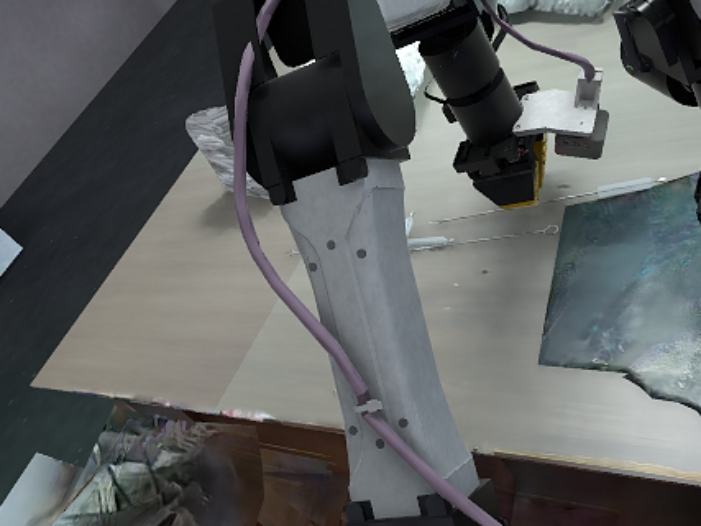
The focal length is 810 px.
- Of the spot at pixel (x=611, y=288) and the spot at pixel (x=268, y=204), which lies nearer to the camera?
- The spot at pixel (x=611, y=288) is closer to the camera.
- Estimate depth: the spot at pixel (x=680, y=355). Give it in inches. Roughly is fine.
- Roughly 24 inches.
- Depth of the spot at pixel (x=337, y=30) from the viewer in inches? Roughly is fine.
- Depth: 17 inches.
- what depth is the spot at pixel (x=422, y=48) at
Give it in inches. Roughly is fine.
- 28 inches from the camera.
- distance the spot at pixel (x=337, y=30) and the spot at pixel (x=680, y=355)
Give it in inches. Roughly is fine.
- My estimate is 15 inches.
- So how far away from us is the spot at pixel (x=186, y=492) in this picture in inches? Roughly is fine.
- 47 inches.
